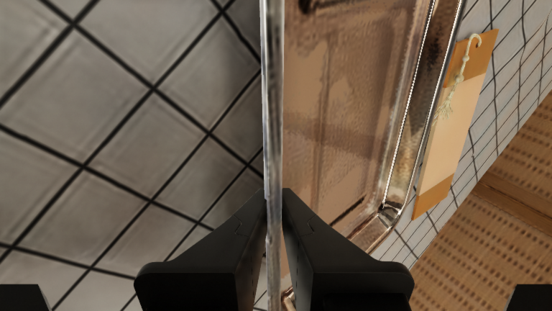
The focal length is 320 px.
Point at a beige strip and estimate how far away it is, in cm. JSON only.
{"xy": [466, 65], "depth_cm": 28.9}
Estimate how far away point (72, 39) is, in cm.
12.2
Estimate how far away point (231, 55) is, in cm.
16.2
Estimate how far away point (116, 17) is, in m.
0.13
